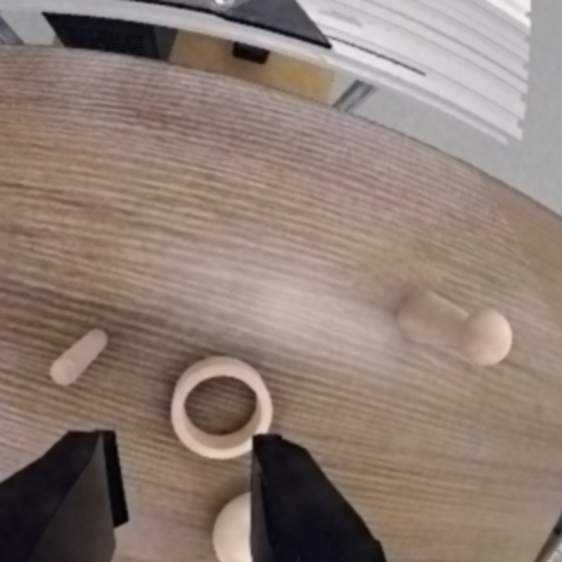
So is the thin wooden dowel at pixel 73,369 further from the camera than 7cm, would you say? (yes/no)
yes
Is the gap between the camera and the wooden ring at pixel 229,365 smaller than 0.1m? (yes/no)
no
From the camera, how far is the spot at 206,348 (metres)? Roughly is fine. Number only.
0.18
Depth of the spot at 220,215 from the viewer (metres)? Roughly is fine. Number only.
0.18
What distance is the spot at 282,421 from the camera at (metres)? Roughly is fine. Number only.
0.19
